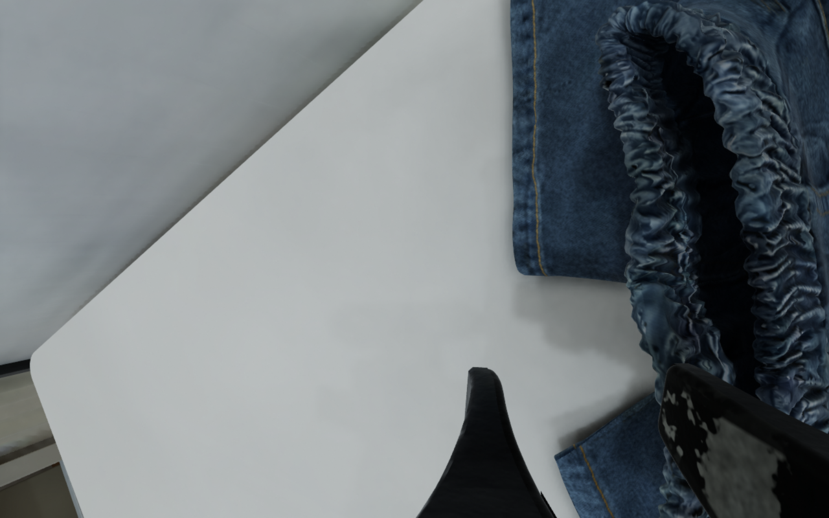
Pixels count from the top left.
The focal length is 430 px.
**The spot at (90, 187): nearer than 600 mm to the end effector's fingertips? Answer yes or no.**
yes

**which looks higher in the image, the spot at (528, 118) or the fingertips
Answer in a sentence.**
The spot at (528, 118) is higher in the image.

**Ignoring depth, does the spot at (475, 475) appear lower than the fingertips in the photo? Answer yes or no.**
Yes.

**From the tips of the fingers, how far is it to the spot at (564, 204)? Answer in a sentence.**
I estimate 144 mm.

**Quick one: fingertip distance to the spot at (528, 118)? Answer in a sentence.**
The fingertips are 174 mm from the spot at (528, 118).

